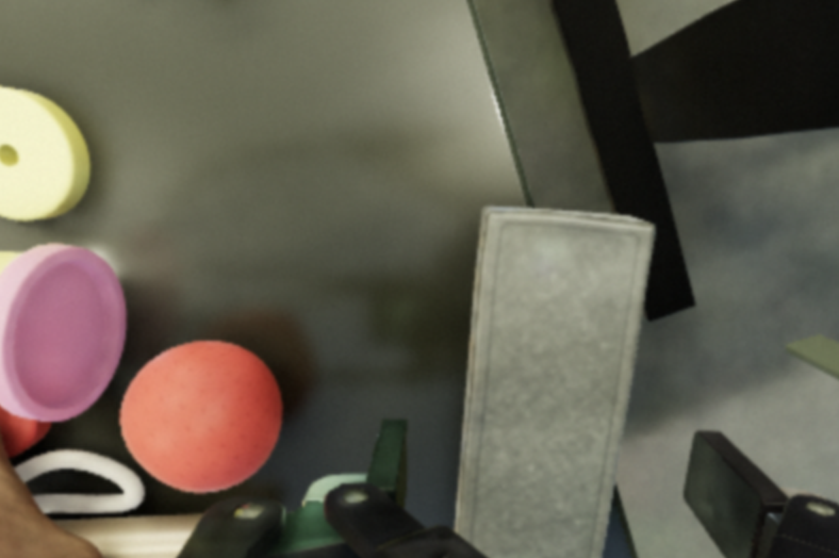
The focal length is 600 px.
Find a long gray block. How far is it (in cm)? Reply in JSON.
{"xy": [548, 292], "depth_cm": 17.2}
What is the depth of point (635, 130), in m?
0.760
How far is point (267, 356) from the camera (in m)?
0.208
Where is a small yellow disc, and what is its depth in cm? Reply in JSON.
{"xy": [26, 143], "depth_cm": 17.4}
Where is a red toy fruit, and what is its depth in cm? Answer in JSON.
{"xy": [211, 414], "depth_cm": 17.0}
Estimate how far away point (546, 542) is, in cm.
20.0
